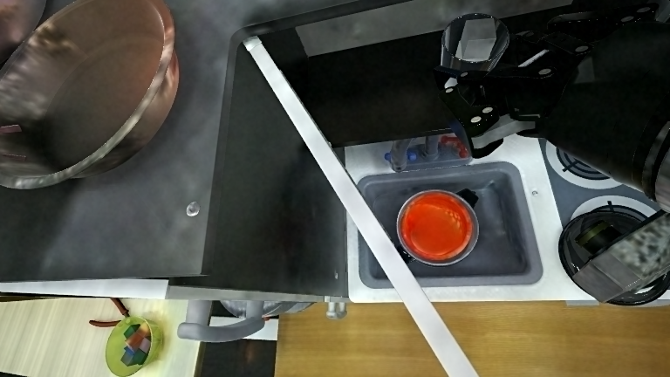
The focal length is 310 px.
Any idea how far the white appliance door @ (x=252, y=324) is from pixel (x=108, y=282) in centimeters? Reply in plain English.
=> A straight line from the white appliance door @ (x=252, y=324) to pixel (x=108, y=282) would be 13.0cm long.
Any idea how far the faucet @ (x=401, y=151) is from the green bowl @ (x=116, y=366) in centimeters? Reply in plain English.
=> A straight line from the faucet @ (x=401, y=151) to the green bowl @ (x=116, y=366) would be 76.7cm long.
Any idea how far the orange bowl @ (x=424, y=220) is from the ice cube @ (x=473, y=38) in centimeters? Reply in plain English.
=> A straight line from the orange bowl @ (x=424, y=220) to the ice cube @ (x=473, y=38) would be 35.9cm long.
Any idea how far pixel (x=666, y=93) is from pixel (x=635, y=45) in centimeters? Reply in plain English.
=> A straight line from pixel (x=666, y=93) to pixel (x=635, y=45) would be 3.0cm long.
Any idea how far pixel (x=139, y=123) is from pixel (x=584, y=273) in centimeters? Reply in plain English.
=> A straight line from pixel (x=139, y=123) to pixel (x=584, y=273) would be 26.1cm long.
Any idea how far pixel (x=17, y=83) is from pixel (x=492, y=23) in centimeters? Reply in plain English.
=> A straight line from pixel (x=17, y=83) to pixel (x=492, y=23) would be 32.4cm long.
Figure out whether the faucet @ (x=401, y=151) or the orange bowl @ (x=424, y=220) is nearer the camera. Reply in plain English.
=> The nearer to the camera, of the orange bowl @ (x=424, y=220) and the faucet @ (x=401, y=151), is the faucet.
